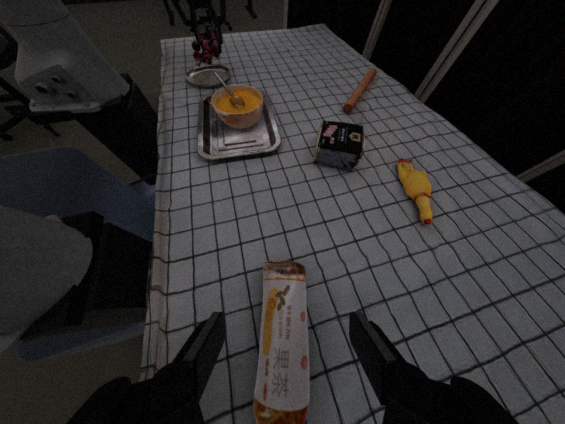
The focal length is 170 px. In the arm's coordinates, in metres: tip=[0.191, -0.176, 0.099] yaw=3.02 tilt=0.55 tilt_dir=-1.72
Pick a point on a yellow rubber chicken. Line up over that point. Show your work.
Yellow rubber chicken: pixel (420, 190)
Spot straight below the gripper: (284, 312)
Offset right in the picture ≈ 0.253 m
Offset up in the picture ≈ 0.190 m
Picture right, in the arm's axes = (cos(yaw), sin(yaw)) = (cos(3.02), sin(3.02)) = (-0.993, 0.121)
Picture up, in the arm's axes = (-sin(yaw), cos(yaw)) = (-0.121, -0.993)
Move = offset right × picture right + offset up × picture up = 0.253 × (-0.993, 0.121) + 0.190 × (-0.121, -0.993) = (-0.274, -0.158) m
New position = tip + move = (0.191, -0.176) + (-0.274, -0.158) = (-0.083, -0.334) m
Length of the move = √((-0.274)² + (-0.158)²) = 0.316 m
Already lined up (within 0.02 m)? 0.316 ≥ 0.02, so no
